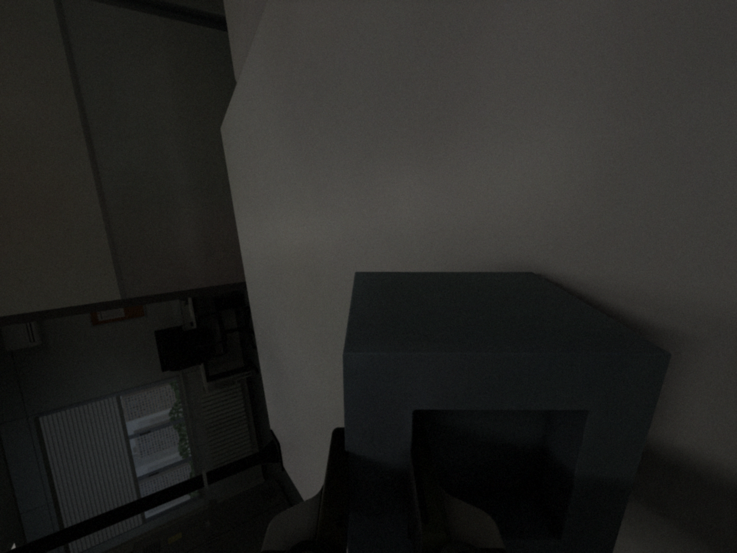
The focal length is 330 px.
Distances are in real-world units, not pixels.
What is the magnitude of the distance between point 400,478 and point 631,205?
132 millimetres

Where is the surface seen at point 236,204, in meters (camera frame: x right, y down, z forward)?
(-0.301, -0.165, 0.755)

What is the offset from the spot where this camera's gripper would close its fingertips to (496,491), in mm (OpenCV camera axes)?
(45, 22, 12)

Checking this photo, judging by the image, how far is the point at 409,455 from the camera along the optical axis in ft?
0.329

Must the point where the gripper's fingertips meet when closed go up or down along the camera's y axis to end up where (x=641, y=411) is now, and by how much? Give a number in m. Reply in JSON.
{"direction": "up", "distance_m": 0.021}

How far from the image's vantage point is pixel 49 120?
1.007 meters

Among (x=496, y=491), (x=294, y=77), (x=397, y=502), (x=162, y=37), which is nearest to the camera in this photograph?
(x=397, y=502)

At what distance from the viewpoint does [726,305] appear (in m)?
0.111

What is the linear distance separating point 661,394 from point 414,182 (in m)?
0.174

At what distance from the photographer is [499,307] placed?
121 millimetres

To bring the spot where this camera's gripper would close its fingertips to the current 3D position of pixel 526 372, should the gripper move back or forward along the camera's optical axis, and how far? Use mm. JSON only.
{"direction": "back", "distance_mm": 22}

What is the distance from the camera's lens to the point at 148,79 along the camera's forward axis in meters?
1.108

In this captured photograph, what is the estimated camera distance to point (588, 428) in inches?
3.83

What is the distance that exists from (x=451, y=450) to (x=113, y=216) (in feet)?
4.562

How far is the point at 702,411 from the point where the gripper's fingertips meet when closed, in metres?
0.119

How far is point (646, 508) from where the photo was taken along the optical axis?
0.465 ft

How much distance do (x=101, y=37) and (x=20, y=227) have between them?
2.099 ft

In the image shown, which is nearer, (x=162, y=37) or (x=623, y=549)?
(x=623, y=549)

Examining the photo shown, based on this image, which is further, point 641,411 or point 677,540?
point 677,540

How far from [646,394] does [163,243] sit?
4.684 ft

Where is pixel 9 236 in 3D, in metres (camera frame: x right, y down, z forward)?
(-1.100, -0.123, 1.015)

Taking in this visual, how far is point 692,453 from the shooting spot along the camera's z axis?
125 millimetres

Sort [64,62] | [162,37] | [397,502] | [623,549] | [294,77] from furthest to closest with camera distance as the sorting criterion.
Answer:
1. [162,37]
2. [64,62]
3. [294,77]
4. [623,549]
5. [397,502]

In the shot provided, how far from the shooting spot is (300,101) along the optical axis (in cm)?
37.2

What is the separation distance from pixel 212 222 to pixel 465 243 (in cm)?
130.9

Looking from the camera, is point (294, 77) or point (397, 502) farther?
point (294, 77)

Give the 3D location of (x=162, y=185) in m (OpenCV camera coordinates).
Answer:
(-0.742, -0.329, 1.194)
